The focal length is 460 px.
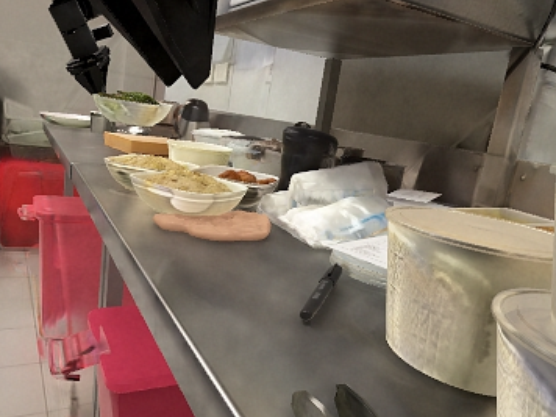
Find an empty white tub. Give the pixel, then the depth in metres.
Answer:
(202, 155), 0.896 metres

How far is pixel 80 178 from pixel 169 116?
1.017 metres

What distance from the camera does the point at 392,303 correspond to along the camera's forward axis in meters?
0.356

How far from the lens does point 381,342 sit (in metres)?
0.372

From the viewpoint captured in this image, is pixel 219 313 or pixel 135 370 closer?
pixel 219 313

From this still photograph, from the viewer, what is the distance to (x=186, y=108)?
164.7cm

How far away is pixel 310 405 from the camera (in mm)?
241

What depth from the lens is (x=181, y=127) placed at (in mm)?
1651

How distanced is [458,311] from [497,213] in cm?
44.8

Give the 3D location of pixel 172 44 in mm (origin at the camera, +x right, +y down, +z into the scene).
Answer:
(-51, -79, 219)

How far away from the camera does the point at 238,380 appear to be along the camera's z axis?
28.8 cm

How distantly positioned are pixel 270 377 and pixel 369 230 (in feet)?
1.256

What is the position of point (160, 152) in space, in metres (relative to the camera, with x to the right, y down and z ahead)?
(-0.346, -0.164, 1.322)

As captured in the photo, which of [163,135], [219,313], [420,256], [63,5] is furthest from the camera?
[163,135]

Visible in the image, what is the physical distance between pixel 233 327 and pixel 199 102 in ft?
4.631

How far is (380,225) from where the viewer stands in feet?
2.165

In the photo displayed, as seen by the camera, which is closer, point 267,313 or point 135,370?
point 267,313

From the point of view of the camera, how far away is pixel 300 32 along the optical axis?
79.7 centimetres
